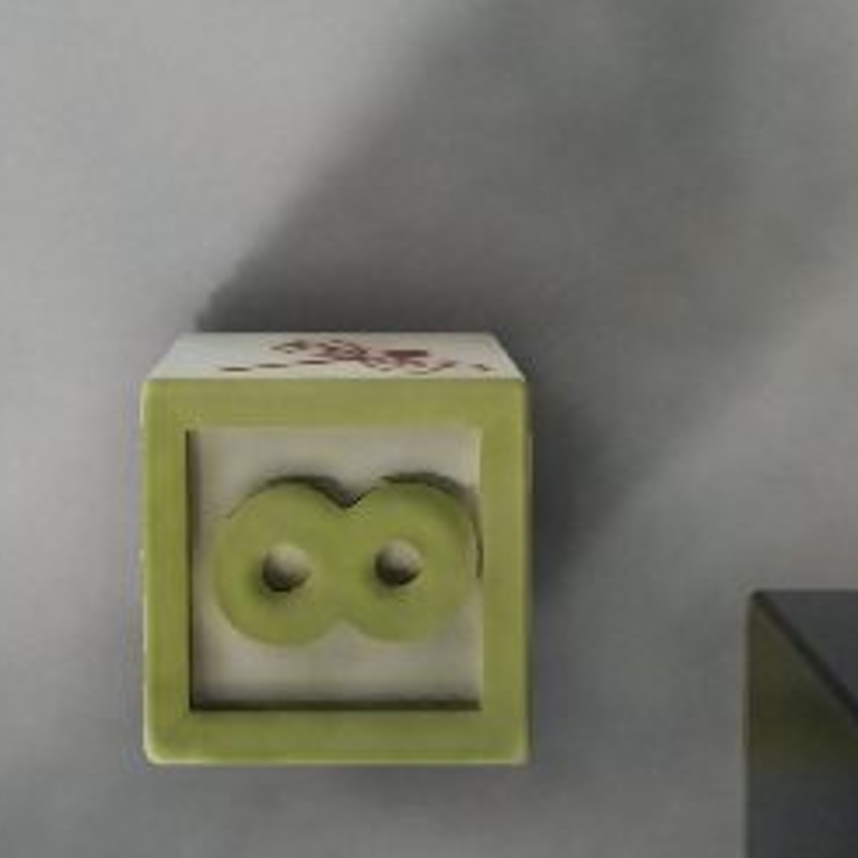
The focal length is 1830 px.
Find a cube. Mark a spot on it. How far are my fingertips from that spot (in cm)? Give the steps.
Where the fingertips would meet: pixel (329, 771), depth ≈ 10.2 cm
Cube: pixel (397, 464), depth ≈ 14.1 cm
Ahead = object depth − fingertip depth = 14.1 − 10.2 = 3.9 cm
Right of the fingertips ≈ 0.5 cm
Down from the fingertips ≈ -1.1 cm
Total distance = √(ahead² + right² + down²) = √(3.9² + 0.5² + (-1.1)²) = 4.1 cm
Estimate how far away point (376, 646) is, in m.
0.14
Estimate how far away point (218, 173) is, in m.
0.17
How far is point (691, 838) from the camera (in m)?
0.17
